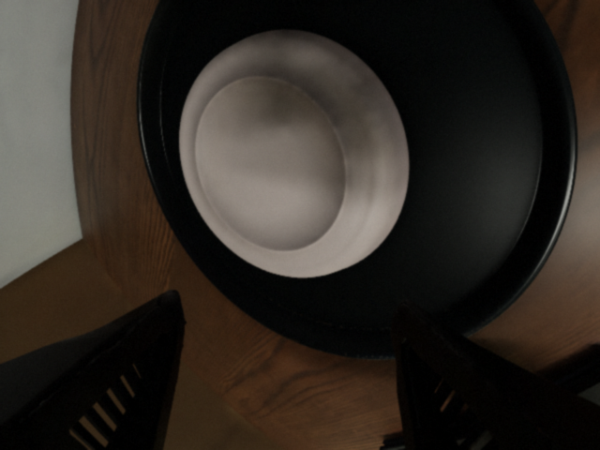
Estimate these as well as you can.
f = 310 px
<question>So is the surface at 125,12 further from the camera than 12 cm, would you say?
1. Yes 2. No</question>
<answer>1</answer>
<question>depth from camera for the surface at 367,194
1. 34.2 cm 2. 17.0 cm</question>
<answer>2</answer>
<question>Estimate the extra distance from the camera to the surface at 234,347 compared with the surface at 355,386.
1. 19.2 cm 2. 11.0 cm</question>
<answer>2</answer>
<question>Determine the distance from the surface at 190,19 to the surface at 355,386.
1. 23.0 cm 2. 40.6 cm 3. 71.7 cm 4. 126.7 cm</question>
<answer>2</answer>
